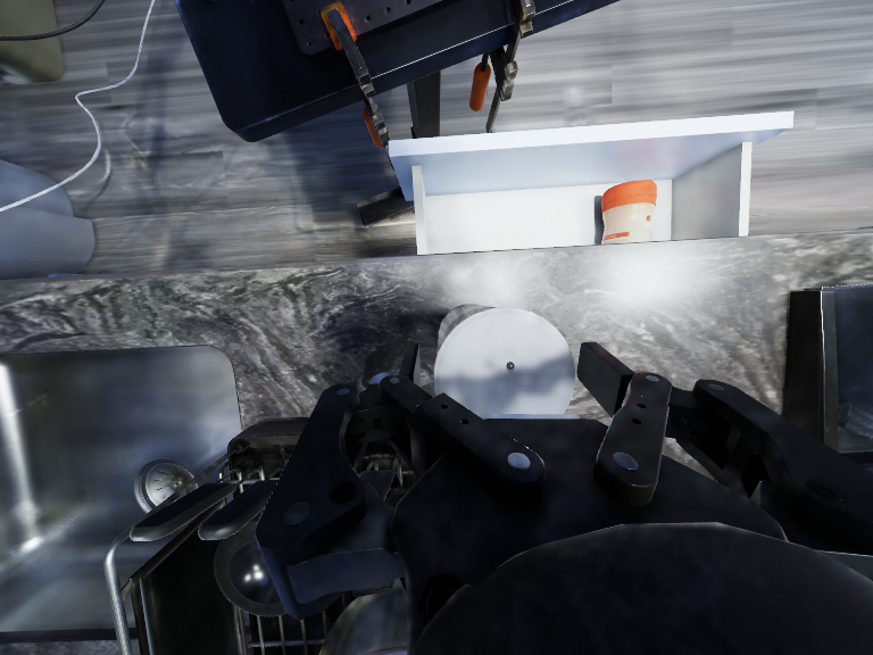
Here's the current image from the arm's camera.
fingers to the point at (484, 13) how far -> Roughly 43.8 cm.
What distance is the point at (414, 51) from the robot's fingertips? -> About 40.6 cm from the point at (414, 51).
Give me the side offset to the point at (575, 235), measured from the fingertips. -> Estimate: 20.4 cm to the right.
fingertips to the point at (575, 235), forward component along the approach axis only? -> Close to 37.3 cm.
